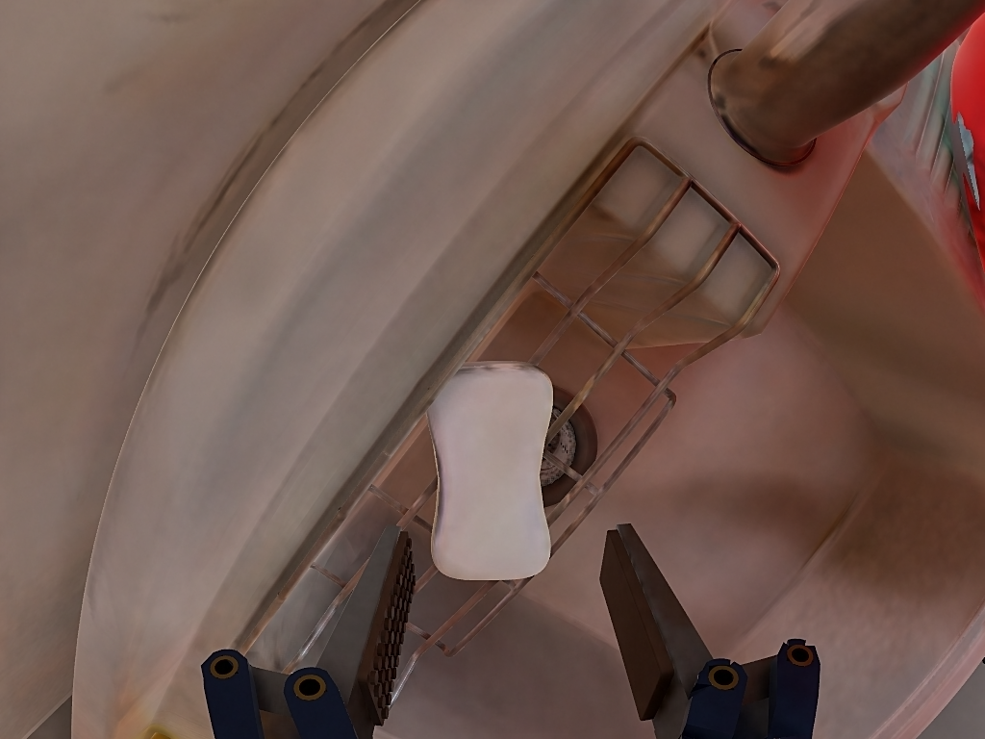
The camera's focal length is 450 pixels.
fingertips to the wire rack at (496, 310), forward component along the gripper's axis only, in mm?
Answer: 35 millimetres.
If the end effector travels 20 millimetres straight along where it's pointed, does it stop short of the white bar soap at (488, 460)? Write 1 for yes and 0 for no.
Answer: 1
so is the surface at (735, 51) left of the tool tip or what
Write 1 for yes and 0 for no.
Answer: 0
